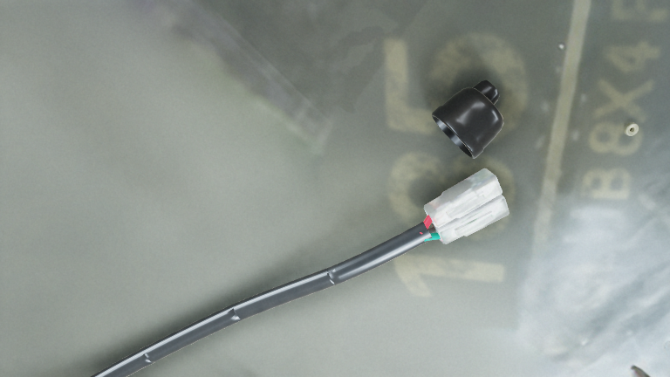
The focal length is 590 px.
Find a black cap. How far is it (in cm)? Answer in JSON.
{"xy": [470, 117], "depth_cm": 17.4}
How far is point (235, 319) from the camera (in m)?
0.21
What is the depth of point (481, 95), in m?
0.18
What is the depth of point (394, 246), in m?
0.20
